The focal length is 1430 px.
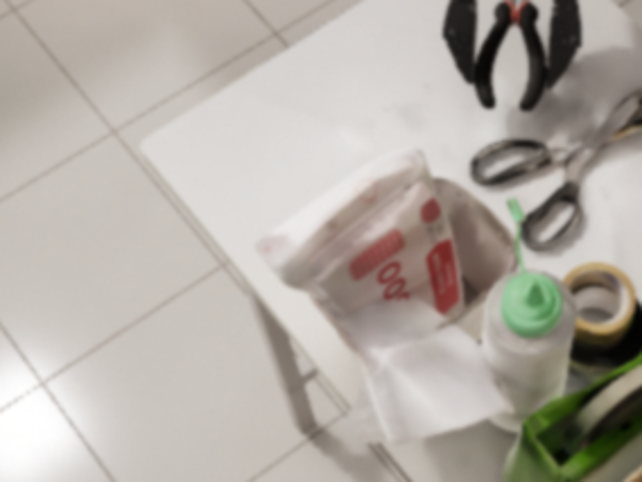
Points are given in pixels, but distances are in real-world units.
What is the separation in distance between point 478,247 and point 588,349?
12.8cm

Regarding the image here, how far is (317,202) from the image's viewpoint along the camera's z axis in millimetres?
1081

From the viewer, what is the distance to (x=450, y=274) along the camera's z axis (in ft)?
3.871

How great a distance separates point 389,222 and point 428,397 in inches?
5.34

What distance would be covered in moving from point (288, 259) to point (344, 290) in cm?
5.8

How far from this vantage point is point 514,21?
1.329 metres

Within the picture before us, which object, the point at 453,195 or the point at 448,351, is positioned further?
the point at 453,195

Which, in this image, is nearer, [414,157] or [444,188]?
[414,157]

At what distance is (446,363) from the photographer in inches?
43.19

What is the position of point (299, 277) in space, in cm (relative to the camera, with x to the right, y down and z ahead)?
(-1.6, 2.7, 108.4)

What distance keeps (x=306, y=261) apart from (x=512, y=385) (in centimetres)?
19.0

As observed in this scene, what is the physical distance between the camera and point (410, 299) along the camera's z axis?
113.6 centimetres

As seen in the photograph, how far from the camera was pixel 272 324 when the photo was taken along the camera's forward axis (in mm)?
1666

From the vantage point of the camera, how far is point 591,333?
1.163 meters

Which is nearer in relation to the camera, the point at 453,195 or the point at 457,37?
the point at 453,195

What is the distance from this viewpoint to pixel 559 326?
1.052 m

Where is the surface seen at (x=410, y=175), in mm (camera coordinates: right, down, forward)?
(69, -51, 1103)

